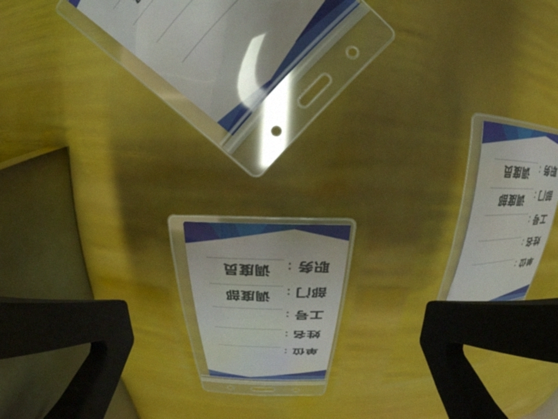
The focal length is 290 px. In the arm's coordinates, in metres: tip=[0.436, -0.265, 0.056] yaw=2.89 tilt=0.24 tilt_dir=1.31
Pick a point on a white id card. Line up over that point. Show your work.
White id card: pixel (271, 314)
Spot straight below the gripper: (277, 252)
Error right in the picture ≈ -0.003 m
Error up in the picture ≈ -0.033 m
Picture right, in the arm's axes = (cos(yaw), sin(yaw)) = (cos(2.89), sin(2.89)) = (-0.969, 0.249)
Picture up, in the arm's axes = (-sin(yaw), cos(yaw)) = (-0.249, -0.969)
Move = error right * picture right + error up * picture up = -0.003 * (-0.969, 0.249) + (-0.033) * (-0.249, -0.969) = (0.011, 0.031) m
Goal = tip + move = (0.436, -0.265) + (0.011, 0.031) = (0.447, -0.234) m
Distance to move = sqrt(0.011^2 + 0.031^2) = 0.033 m
Lined up before moving (within 0.02 m)? 0.033 >= 0.02, so no
